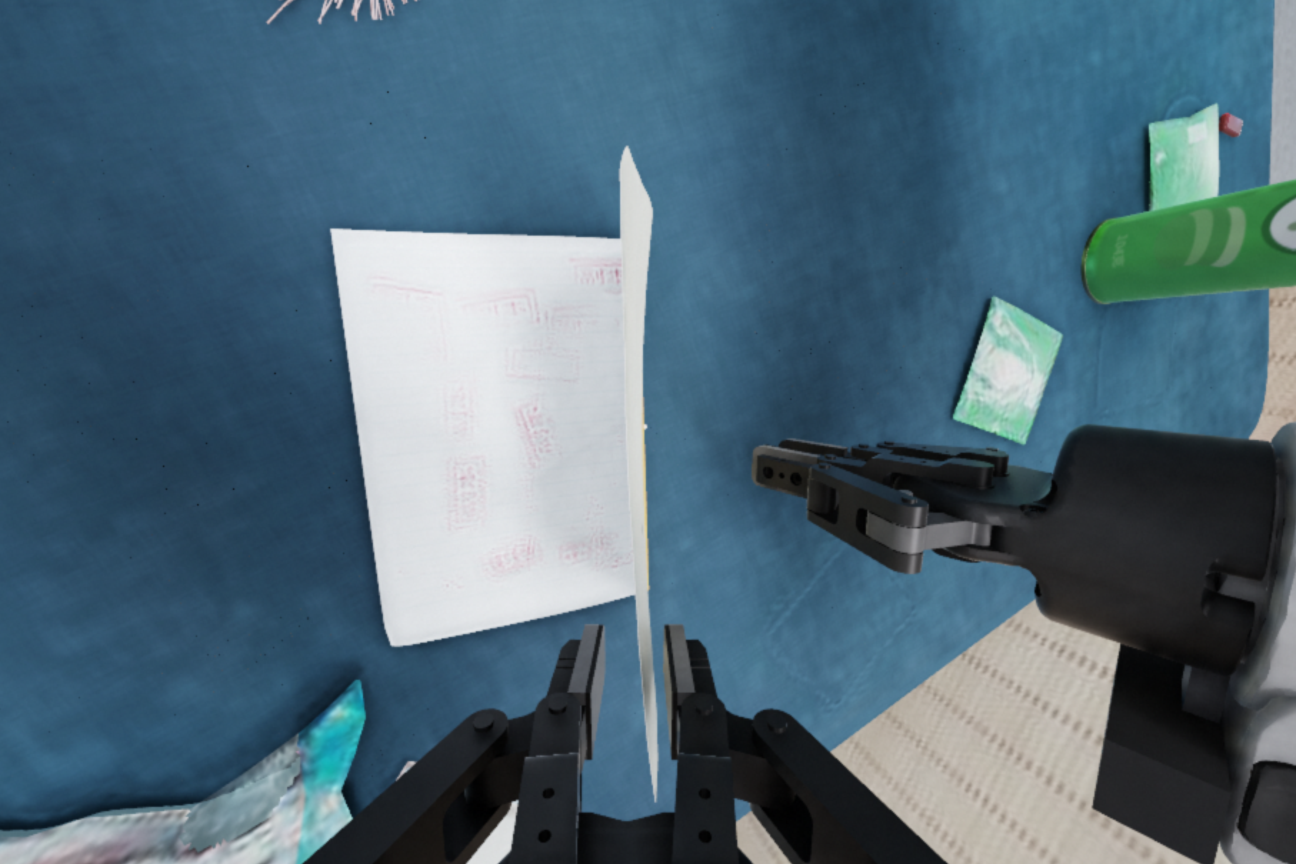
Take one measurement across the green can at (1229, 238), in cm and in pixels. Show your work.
Real size ≈ 6.7 cm
Endpoints: (1226, 194), (1234, 291)
Size in the image = √((1234 − 1226)² + (291 − 194)²) = 97 px
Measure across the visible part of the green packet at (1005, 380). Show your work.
Real size ≈ 9.6 cm
Endpoints: (989, 431), (1028, 314)
Size in the image = √((1028 − 989)² + (431 − 314)²) = 123 px
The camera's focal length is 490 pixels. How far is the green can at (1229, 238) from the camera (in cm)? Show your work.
Distance = focal length × real size / size in the image = 490 × 6.7 / 97 = 33.8 cm
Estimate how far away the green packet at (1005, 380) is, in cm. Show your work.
Distance = focal length × real size / size in the image = 490 × 9.6 / 123 = 38.2 cm
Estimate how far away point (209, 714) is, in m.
0.238
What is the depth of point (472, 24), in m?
0.232
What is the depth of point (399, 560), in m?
0.253
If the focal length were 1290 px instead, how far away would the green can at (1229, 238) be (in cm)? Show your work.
Distance = focal length × real size / size in the image = 1290 × 6.7 / 97 = 89.1 cm
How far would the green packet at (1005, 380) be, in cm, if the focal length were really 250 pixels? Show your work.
Distance = focal length × real size / size in the image = 250 × 9.6 / 123 = 19.5 cm
